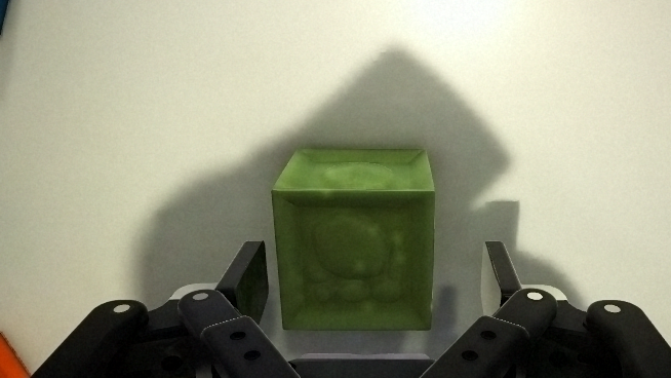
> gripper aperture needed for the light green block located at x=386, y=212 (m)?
0.054 m
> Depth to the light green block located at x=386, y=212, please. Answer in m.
0.191 m
